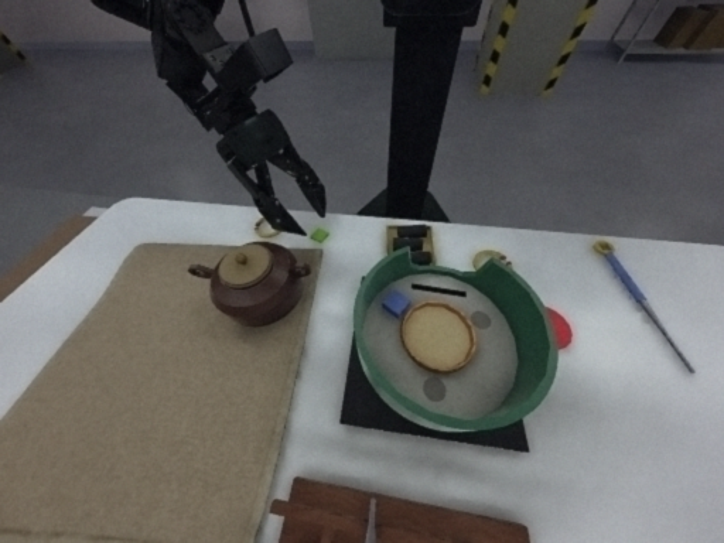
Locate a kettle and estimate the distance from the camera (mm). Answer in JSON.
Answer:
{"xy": [249, 296], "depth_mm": 278}

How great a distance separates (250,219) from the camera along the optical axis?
18.07 inches

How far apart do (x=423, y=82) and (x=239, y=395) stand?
0.766 meters

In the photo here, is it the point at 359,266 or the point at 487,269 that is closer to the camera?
the point at 487,269

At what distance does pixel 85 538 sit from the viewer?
0.697 feet

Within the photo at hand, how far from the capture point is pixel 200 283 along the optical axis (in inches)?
14.49

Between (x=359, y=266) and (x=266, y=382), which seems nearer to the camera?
(x=266, y=382)

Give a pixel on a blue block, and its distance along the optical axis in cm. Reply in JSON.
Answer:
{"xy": [400, 303], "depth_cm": 27.1}

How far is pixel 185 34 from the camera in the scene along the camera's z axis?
0.768ft

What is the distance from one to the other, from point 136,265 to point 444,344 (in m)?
0.494

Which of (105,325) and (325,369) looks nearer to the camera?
(325,369)

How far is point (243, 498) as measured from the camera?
0.223m

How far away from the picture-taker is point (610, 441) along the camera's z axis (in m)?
0.242

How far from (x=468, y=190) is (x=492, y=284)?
1.656 metres

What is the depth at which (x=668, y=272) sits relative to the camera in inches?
13.86

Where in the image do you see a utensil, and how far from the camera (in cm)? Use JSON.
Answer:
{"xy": [621, 272], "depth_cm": 34.5}

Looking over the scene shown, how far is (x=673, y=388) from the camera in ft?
0.876

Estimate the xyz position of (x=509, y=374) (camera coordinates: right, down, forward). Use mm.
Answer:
(147, 102, 235)

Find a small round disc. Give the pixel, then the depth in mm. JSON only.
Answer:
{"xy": [434, 340], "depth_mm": 254}

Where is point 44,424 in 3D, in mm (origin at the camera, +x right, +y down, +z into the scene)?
(-357, 172, 266)

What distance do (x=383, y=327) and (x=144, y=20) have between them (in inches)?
17.20

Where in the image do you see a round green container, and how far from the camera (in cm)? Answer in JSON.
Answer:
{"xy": [481, 390], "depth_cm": 22.7}
